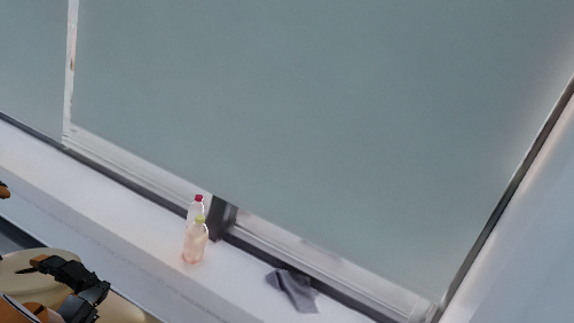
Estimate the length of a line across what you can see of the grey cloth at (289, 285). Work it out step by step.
Actual span ≈ 24.0 cm
Opposite edges: (272, 270), (320, 311)
Span in pixels = sqrt((320 - 272)^2 + (311 - 270)^2) = 63 px
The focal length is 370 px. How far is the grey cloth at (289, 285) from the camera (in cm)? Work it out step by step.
Distance = focal length * actual span / span in pixels = 370 * 24.0 / 63 = 141.0 cm
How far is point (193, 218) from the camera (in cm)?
146.5
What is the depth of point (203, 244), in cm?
137.5
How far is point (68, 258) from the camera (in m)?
1.031
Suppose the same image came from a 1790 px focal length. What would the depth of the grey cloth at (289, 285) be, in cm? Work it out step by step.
Distance = focal length * actual span / span in pixels = 1790 * 24.0 / 63 = 681.9 cm
